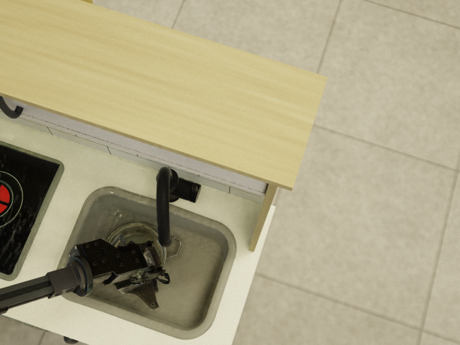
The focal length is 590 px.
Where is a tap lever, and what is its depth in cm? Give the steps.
Pixel: (192, 198)
Endpoints: (192, 202), (197, 183)
Apparent size = √((197 - 192)² + (202 - 183)²) = 20 px
Physical size ≈ 2.9 cm
Depth = focal length · physical size / apparent size = 590 · 2.9 / 20 = 85.5 cm
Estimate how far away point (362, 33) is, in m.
1.796
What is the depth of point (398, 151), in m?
1.681
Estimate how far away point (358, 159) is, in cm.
167.0
